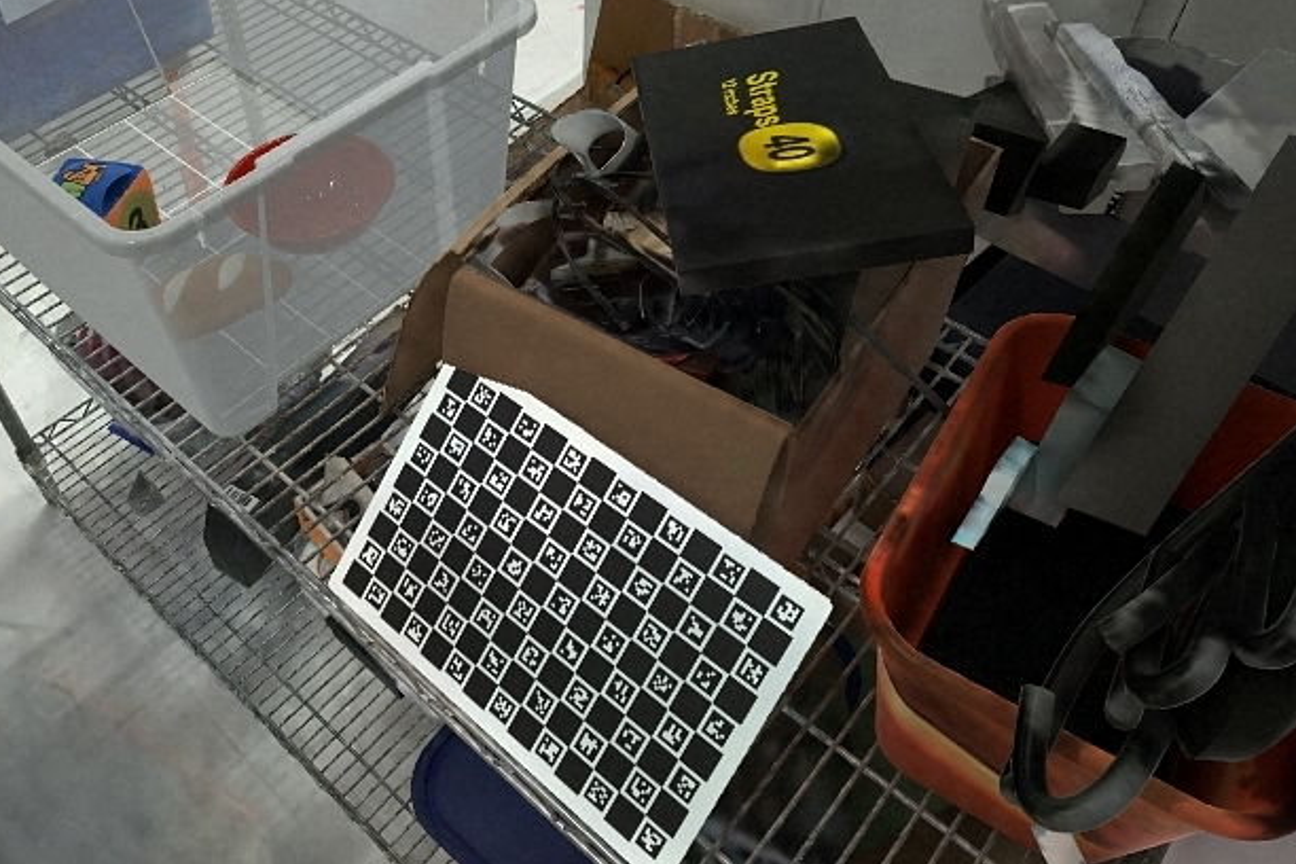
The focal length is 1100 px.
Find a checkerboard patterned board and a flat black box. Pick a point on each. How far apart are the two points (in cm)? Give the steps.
Checkerboard patterned board: at (630, 617), depth ≈ 67.4 cm
Flat black box: at (826, 178), depth ≈ 67.8 cm
Offset in the image plane ≈ 29.4 cm
Depth offset = 67.8 − 67.4 = 0.4 cm
Distance = √(offset in the image plane² + depth offset²) = √(29.4² + 0.4²) = 29.4 cm
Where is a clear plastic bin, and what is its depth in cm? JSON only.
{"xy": [392, 37], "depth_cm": 101.2}
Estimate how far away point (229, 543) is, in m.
1.41
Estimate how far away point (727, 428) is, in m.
0.65
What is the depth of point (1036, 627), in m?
0.62
